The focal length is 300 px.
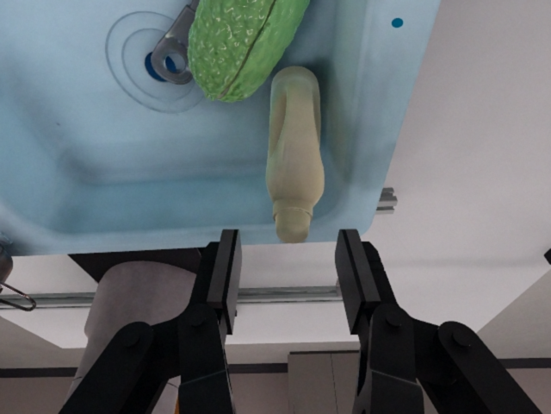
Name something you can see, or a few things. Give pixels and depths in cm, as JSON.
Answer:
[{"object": "cream lumpy toy", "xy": [285, 187], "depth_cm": 13.9}, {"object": "green bitter melon", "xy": [219, 47], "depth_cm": 13.3}]

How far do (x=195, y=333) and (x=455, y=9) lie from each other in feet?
0.768

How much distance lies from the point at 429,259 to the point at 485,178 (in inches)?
5.74

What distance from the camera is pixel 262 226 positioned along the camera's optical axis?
0.645 feet

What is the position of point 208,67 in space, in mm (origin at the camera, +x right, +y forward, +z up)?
(-32, 141, 66)

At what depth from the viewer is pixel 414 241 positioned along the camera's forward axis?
0.371 metres

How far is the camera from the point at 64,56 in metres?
0.173

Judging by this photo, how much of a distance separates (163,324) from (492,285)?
52.4cm

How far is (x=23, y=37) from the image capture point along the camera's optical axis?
0.165 m

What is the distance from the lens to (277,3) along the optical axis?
12.1 cm

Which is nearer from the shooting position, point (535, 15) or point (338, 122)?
point (338, 122)

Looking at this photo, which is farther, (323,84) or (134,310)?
(134,310)

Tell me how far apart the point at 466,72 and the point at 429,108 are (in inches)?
1.29

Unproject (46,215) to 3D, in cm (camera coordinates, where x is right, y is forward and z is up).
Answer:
(-15.7, 20.4, -0.6)

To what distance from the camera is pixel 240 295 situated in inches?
18.22

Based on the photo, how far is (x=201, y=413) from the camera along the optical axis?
69 millimetres

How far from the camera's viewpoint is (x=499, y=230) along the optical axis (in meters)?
0.355

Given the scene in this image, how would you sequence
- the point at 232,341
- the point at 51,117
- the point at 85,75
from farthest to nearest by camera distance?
the point at 232,341 → the point at 51,117 → the point at 85,75
